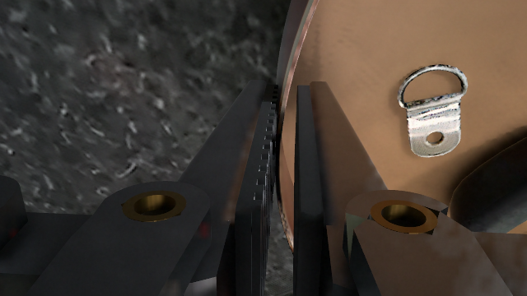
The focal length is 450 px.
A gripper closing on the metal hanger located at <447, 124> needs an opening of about 1.7 centimetres.
